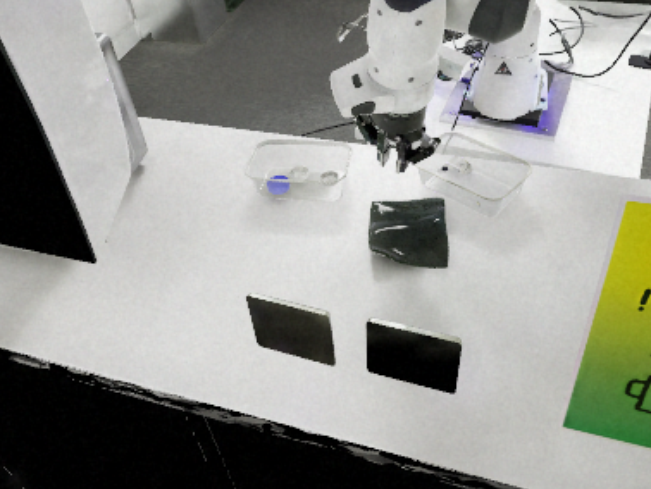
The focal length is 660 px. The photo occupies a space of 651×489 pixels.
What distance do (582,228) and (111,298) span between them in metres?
0.726

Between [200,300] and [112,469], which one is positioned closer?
[200,300]

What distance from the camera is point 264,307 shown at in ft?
2.134

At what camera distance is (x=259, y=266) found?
102.3 centimetres

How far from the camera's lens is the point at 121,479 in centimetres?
119.7

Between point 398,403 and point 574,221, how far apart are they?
0.421 meters

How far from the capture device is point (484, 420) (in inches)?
31.57

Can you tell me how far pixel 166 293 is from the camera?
1001 millimetres

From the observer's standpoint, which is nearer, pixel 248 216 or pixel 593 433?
pixel 593 433

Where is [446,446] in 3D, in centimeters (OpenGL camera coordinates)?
(14.2, -23.7, -78.4)

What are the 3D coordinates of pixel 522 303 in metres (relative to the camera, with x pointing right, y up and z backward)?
(0.273, -0.082, -0.920)

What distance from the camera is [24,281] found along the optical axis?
3.447 ft

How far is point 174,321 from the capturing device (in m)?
0.961

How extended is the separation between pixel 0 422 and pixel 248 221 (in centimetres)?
59.3

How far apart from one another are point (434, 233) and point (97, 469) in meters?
0.741

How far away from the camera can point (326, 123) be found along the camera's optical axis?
2842 mm

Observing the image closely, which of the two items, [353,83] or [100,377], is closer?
[353,83]
